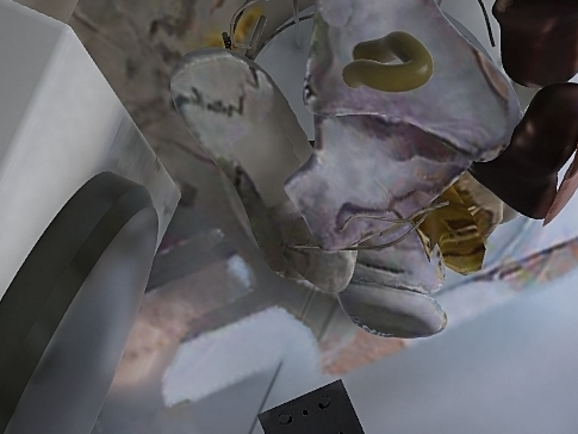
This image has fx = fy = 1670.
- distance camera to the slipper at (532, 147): 1.5 metres
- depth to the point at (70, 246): 1.4 metres
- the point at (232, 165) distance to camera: 1.5 metres
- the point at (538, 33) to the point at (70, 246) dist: 0.5 metres
